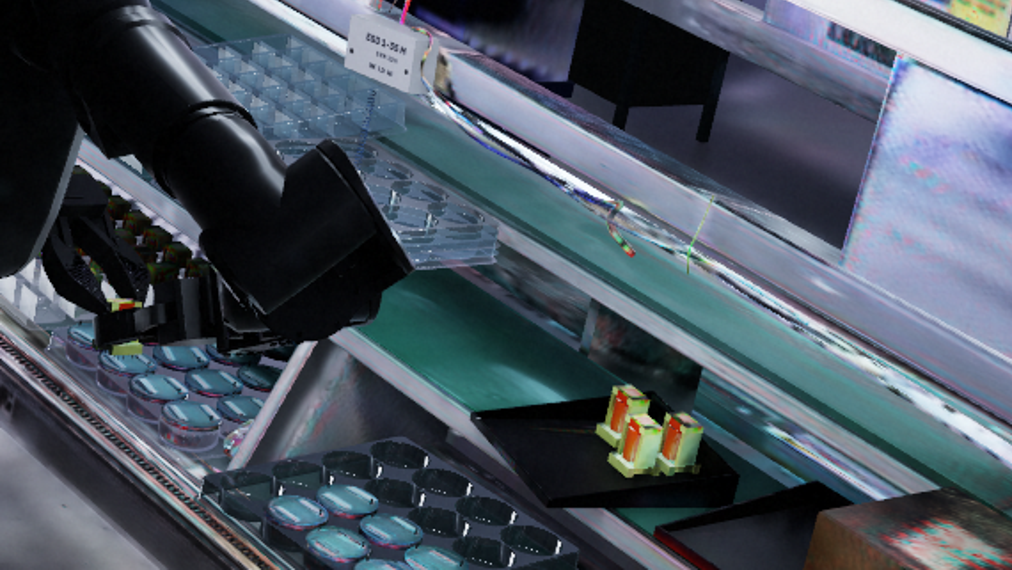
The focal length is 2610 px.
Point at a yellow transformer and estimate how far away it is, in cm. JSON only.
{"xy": [632, 450], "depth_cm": 232.0}
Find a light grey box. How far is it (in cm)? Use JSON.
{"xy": [396, 48], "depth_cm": 239.1}
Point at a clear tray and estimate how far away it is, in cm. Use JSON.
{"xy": [205, 441], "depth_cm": 259.6}
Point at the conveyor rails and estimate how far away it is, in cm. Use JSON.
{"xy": [11, 331], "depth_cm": 279.8}
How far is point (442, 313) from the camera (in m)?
2.622
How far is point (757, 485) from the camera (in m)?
2.382
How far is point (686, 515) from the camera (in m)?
2.286
